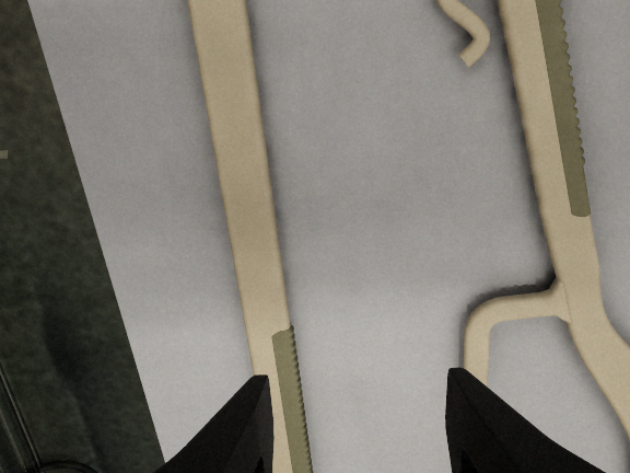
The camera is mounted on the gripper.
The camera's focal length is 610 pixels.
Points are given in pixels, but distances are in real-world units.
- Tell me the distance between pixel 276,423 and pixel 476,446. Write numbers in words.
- ninety-two millimetres
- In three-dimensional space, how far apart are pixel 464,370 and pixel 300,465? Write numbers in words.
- eighty-nine millimetres
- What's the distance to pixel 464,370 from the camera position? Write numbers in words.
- one hundred eight millimetres
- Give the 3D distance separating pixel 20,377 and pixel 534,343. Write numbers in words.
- nine hundred ninety-eight millimetres
